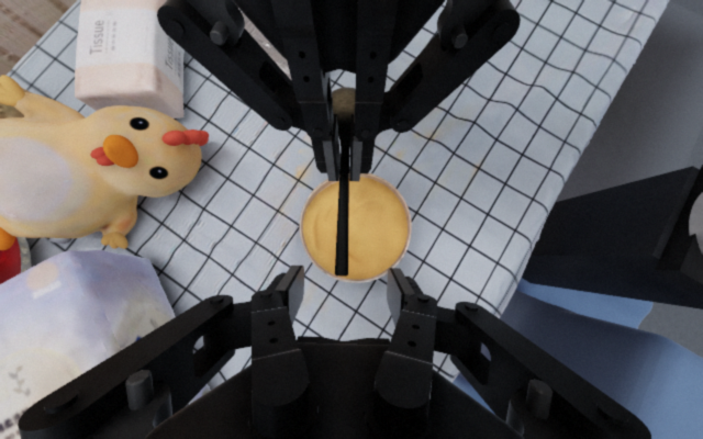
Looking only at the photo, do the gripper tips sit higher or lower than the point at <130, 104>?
The gripper tips are lower in the photo.
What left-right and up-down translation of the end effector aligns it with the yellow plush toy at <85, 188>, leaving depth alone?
Lining the jaws up with the yellow plush toy requires a translation of 9.7 inches left and 2.1 inches up.
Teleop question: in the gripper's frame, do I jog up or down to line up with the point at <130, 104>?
In the tool frame, pointing straight at the point at <130, 104> requires the gripper to move up.
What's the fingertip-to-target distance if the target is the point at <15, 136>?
Distance from the claw tips to the point at <15, 136> is estimated at 12.3 inches.
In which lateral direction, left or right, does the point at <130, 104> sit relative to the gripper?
To line up with the point at <130, 104>, the gripper must shift left.
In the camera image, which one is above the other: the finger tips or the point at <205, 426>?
In the camera image, the finger tips are above the point at <205, 426>.
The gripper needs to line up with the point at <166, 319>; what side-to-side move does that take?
To be in line with the point at <166, 319>, the fingertips should slide 7.7 inches left.
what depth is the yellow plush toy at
The z-distance from the camera to the yellow plush toy is 9.2 inches.
